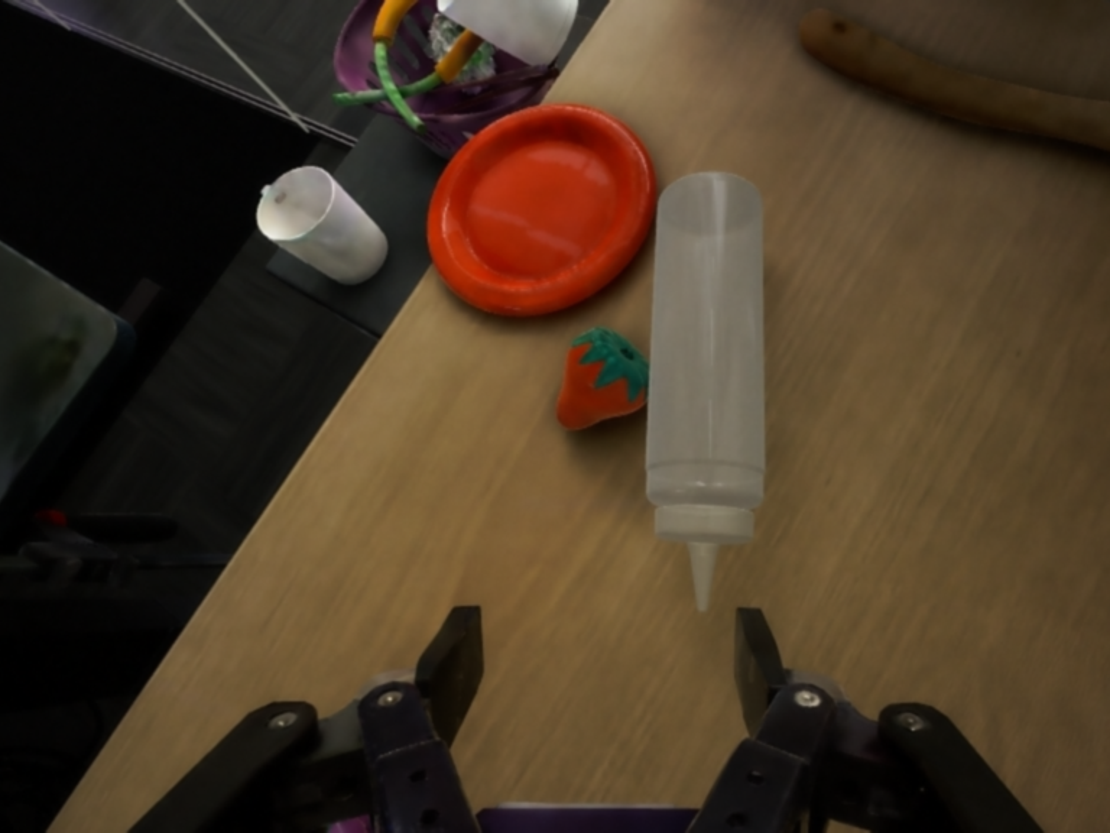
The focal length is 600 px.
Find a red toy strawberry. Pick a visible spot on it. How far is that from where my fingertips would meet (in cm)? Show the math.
Where the fingertips would meet: at (607, 624), depth ≈ 17.4 cm
Red toy strawberry: at (591, 395), depth ≈ 26.7 cm
Ahead = object depth − fingertip depth = 26.7 − 17.4 = 9.3 cm
Right of the fingertips ≈ -1.0 cm
Down from the fingertips ≈ -6.9 cm
Distance = √(ahead² + right² + down²) = √(9.3² + (-1.0)² + (-6.9)²) = 11.6 cm
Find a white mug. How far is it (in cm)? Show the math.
Pixel: (343, 233)
Edge pixels: (293, 255), (352, 199)
Apparent size = √((352 − 293)² + (255 − 199)²) = 81 px
Real size ≈ 7.1 cm
Depth = focal length × real size ÷ apparent size = 600 × 7.1 ÷ 81 = 52.6 cm
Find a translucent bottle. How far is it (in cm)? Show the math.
Pixel: (694, 324)
Edge pixels: (650, 338), (763, 342)
Apparent size = √((763 − 650)² + (342 − 338)²) = 113 px
Real size ≈ 4.9 cm
Depth = focal length × real size ÷ apparent size = 600 × 4.9 ÷ 113 = 26.0 cm
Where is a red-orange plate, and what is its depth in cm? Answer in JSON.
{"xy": [528, 229], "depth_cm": 34.2}
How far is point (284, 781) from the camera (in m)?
0.11
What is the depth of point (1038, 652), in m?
0.24
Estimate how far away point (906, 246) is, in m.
0.29
